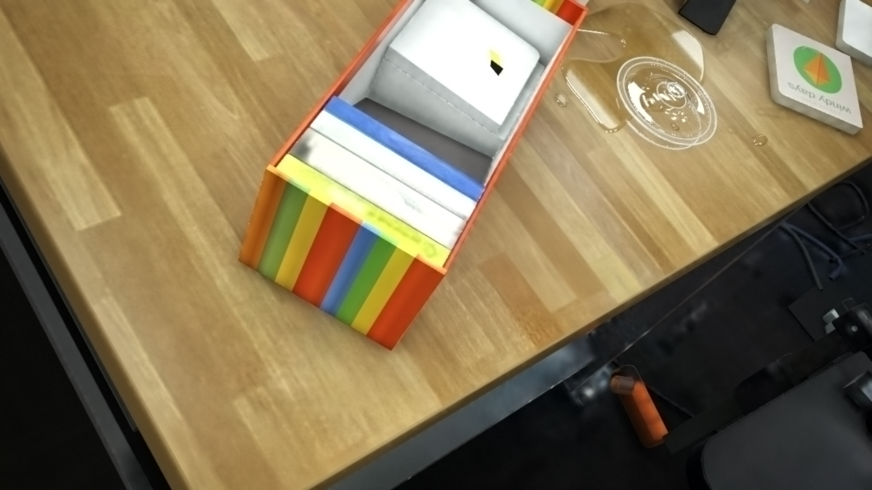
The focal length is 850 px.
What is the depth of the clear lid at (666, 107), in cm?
70.6
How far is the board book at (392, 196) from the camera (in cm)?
45.5
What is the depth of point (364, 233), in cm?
43.8
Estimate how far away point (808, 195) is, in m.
0.744
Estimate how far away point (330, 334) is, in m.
0.502
